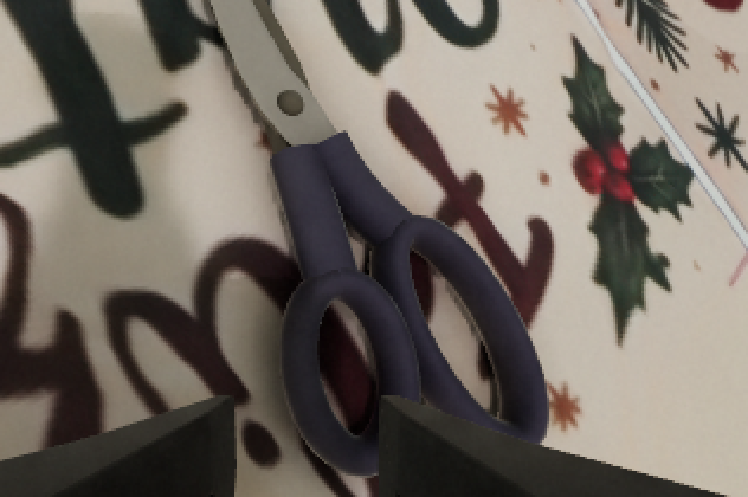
Give me the fingertip distance to the purple handled scissors at pixel (387, 308). Use millimeters. -> Around 54 millimeters
How far ahead along the tool axis is the point at (488, 110) from the TCP? Use millimeters. -> Around 111 millimeters
How far should you strafe to line up with the point at (488, 110)? Use millimeters. -> Right by 66 millimeters
